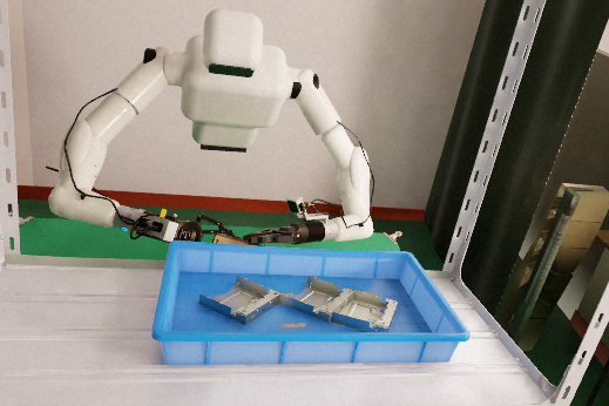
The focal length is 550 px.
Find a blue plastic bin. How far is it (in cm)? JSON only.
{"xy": [178, 335], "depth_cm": 87.8}
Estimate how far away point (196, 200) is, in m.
3.272
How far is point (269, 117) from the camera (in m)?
1.751
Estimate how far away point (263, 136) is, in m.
3.194
